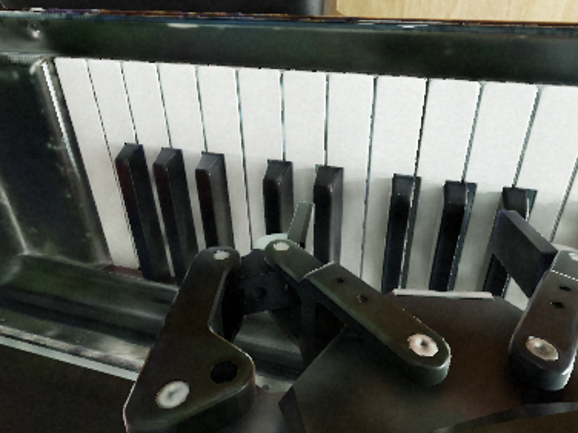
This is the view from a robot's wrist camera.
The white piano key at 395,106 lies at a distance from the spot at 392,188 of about 0.04 m.
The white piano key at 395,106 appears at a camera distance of 0.15 m.
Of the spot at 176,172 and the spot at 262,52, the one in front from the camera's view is the spot at 262,52.
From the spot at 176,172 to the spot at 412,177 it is 0.14 m.
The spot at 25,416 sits 0.21 m from the camera.
